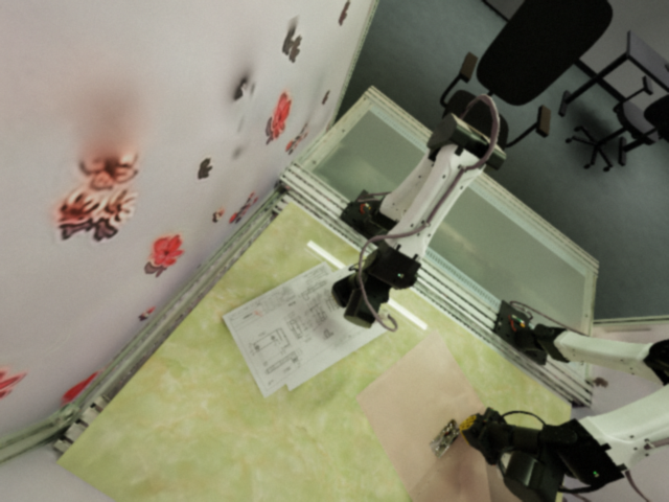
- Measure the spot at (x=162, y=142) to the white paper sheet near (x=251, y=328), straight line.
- 431 mm
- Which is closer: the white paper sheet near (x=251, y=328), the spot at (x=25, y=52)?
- The spot at (x=25, y=52)
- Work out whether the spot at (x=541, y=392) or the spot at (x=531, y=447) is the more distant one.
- The spot at (x=541, y=392)
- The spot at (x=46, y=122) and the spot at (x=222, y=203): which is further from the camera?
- The spot at (x=222, y=203)
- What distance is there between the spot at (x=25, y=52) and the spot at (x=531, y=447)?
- 848 mm
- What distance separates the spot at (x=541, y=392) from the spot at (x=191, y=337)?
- 1025 mm
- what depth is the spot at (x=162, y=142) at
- 313 mm
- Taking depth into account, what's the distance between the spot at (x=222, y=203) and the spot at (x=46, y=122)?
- 353 mm
